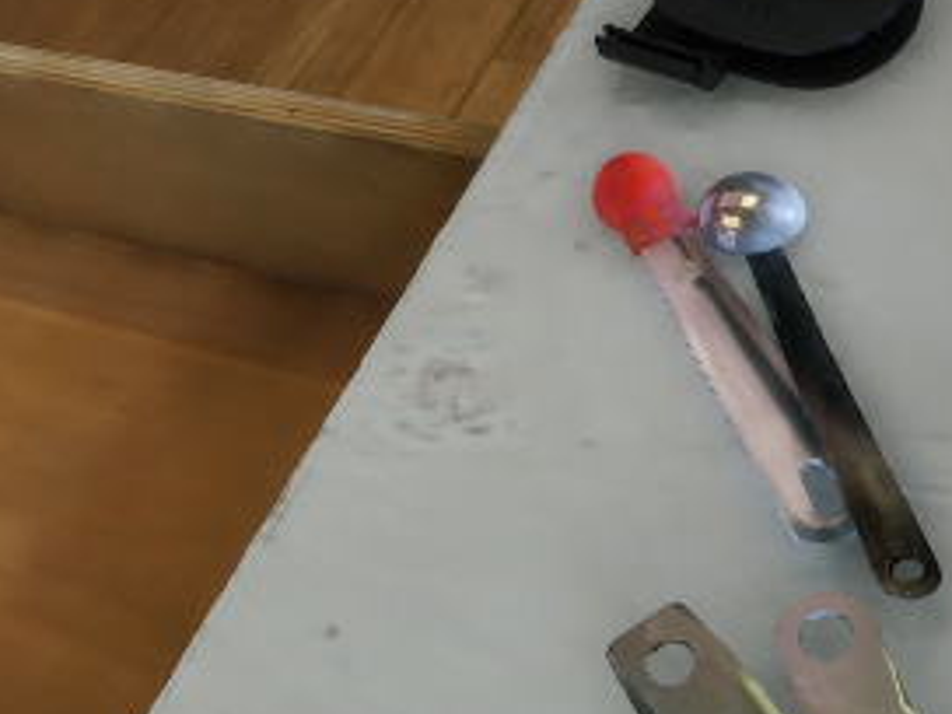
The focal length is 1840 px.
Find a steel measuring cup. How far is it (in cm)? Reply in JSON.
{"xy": [869, 680], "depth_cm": 28.7}
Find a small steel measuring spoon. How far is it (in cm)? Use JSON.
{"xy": [848, 442], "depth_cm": 34.3}
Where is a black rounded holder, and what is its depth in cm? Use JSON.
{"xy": [757, 12], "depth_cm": 42.4}
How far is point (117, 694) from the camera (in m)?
0.534
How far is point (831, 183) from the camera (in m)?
0.401
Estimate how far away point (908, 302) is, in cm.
37.3
